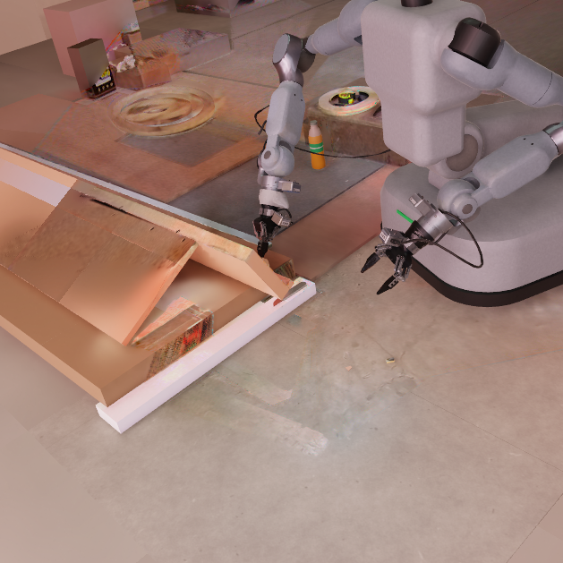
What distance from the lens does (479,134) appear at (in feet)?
5.938

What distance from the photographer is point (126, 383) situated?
179.0 centimetres

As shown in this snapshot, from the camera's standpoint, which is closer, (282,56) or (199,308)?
(199,308)

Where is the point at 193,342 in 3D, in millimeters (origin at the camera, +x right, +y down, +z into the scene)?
(-240, 166, 1920)

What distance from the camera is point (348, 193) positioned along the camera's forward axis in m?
2.612

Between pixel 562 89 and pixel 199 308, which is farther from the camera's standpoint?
pixel 199 308

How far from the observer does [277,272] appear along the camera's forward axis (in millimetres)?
2086

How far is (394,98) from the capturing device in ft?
5.734

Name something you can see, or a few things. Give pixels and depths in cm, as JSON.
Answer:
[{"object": "large wooden panel", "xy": [124, 260], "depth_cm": 203.3}, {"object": "orange drink bottle", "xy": [319, 149], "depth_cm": 275.1}]

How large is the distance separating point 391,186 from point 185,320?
73.1 centimetres

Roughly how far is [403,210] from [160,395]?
2.804 feet

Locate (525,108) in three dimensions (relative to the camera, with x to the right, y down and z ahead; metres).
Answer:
(0.666, -0.471, 1.915)

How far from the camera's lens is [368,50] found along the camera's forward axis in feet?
5.843

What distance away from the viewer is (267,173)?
208.3 centimetres

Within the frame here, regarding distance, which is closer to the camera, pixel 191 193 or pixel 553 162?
pixel 553 162

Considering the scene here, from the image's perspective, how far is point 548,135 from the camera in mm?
1629

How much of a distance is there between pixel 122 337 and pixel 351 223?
0.936 metres

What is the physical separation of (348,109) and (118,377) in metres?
1.524
